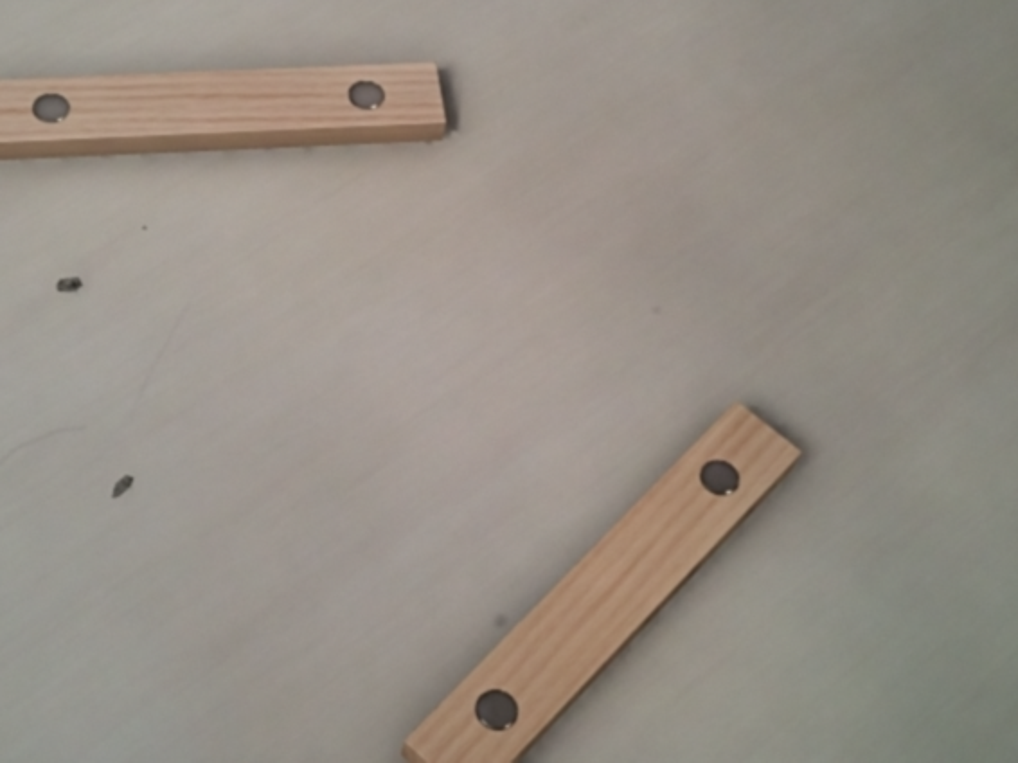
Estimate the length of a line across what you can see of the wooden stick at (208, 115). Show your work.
Physical size ≈ 1.9 cm
Edge pixels: (207, 72), (210, 150)
Size in the image = √((210 − 207)² + (150 − 72)²) = 78 px
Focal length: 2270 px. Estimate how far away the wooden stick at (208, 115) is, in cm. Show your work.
Depth = focal length × physical size ÷ size in the image = 2270 × 1.9 ÷ 78 = 55.3 cm
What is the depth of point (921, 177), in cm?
52.6
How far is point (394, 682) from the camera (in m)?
0.446
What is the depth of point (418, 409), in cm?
48.1
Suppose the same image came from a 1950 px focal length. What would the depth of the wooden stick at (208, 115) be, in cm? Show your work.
Depth = focal length × physical size ÷ size in the image = 1950 × 1.9 ÷ 78 = 47.5 cm
